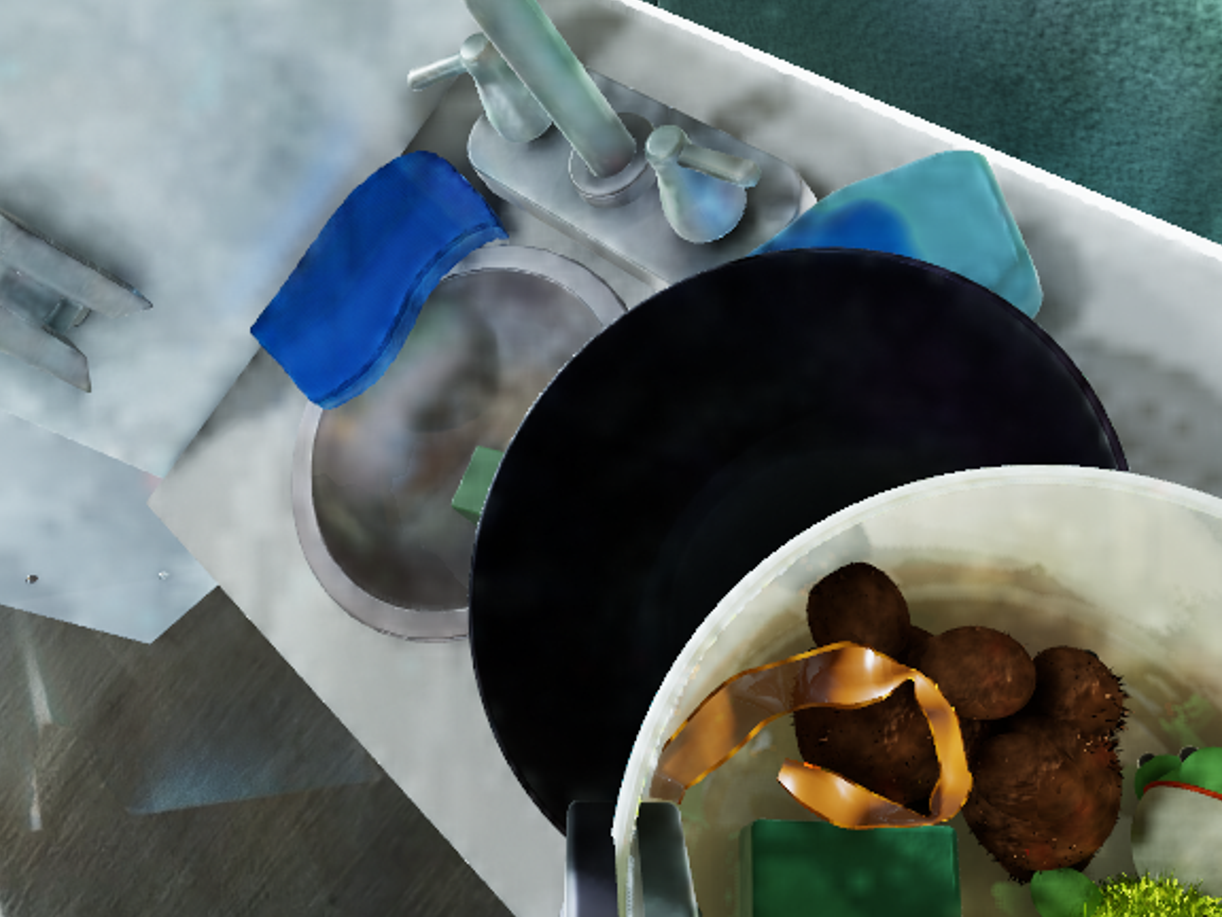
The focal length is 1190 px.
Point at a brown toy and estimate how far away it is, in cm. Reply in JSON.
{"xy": [879, 682], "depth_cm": 18.3}
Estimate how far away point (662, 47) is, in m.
0.480
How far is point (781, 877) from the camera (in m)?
0.184
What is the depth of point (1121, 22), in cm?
58.7
